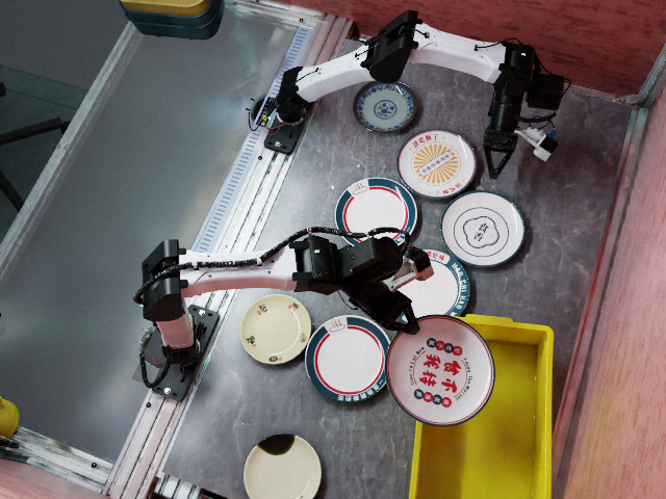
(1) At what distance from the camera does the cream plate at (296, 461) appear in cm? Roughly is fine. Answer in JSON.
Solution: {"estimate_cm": 136}
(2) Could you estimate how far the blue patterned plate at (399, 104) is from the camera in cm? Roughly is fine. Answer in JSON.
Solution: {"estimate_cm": 165}
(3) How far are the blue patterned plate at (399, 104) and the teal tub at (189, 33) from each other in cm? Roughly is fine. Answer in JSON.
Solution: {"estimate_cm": 56}
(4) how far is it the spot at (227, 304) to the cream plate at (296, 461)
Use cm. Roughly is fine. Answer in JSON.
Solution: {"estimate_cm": 36}
